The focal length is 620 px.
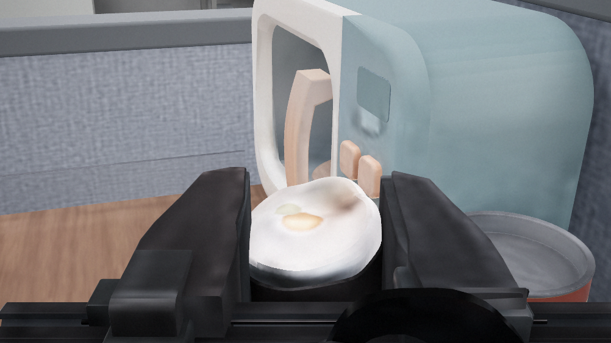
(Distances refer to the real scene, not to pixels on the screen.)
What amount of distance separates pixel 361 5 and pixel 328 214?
0.681 ft

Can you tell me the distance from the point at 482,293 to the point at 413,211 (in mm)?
27

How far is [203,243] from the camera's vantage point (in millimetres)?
102

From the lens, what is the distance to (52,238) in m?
0.401

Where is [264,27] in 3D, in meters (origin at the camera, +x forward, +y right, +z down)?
(0.416, -0.027, -0.096)

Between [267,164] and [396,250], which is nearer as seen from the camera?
[396,250]

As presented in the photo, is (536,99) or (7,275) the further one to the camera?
(7,275)

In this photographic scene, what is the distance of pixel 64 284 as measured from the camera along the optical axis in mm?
354

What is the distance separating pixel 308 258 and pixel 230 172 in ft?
0.081

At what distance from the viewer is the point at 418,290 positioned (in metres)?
0.080

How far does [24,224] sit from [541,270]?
332 mm

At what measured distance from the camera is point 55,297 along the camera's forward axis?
342 millimetres

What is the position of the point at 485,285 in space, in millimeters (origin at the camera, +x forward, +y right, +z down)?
(88, 25, 16)

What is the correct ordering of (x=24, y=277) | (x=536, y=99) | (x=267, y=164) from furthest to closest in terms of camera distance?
1. (x=267, y=164)
2. (x=24, y=277)
3. (x=536, y=99)

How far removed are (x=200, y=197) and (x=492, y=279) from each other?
0.055 meters

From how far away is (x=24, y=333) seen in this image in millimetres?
93

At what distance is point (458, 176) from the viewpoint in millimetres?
264

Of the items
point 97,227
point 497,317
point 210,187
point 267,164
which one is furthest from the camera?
point 267,164

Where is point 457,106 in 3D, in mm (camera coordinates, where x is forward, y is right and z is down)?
(252, 61, -26)

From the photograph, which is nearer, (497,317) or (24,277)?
(497,317)

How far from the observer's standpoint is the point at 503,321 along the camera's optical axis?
3.15 inches

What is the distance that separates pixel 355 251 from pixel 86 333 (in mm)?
50

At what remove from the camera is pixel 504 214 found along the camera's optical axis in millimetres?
262
